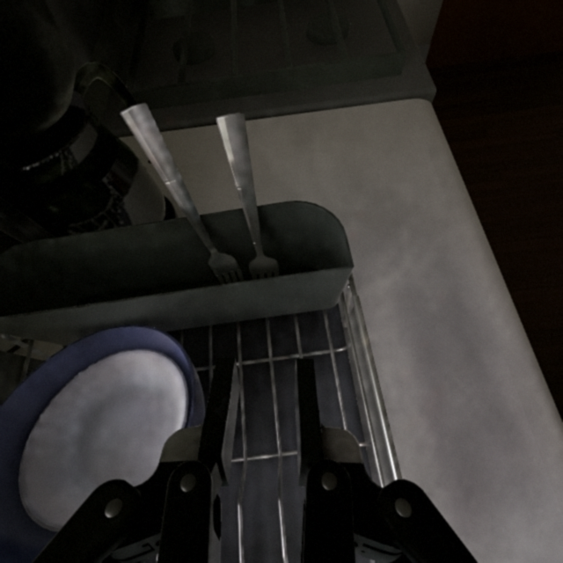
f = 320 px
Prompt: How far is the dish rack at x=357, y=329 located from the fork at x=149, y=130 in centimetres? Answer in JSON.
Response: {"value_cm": 22.1}

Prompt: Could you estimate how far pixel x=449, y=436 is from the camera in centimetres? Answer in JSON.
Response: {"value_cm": 31.5}

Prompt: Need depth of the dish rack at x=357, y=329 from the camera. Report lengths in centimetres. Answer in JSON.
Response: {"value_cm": 27.6}

